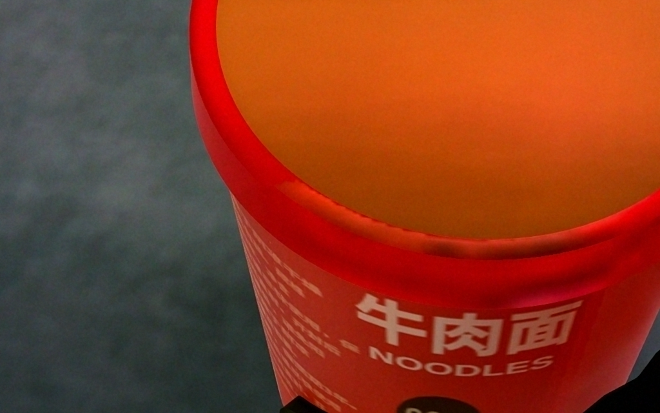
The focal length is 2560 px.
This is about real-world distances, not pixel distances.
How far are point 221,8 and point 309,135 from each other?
3.5 centimetres

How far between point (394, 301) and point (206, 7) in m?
0.067

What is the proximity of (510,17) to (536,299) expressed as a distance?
0.188 ft

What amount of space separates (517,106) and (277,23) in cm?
4.9

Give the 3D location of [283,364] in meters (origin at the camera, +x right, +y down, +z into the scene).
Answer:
(-0.010, 0.034, 0.547)

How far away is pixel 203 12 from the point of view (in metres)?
0.488

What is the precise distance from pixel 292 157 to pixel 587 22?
0.065 meters

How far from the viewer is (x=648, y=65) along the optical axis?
483 mm

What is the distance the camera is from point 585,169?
468mm

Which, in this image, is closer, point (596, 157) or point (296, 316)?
point (596, 157)

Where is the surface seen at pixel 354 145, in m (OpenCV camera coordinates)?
(0.005, -0.011, 0.471)

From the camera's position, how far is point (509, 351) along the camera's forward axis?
0.493 m

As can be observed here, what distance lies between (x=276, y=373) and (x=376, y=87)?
107 mm

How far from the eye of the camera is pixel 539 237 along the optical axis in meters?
0.459

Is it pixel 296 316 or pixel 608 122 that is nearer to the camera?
pixel 608 122

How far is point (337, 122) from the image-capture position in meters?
0.474

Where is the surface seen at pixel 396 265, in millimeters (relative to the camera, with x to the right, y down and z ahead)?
(12, 11, 461)

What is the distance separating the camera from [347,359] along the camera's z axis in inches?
20.09

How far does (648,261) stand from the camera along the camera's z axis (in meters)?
0.472

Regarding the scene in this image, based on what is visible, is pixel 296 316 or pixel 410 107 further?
pixel 296 316

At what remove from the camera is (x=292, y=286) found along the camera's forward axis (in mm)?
500
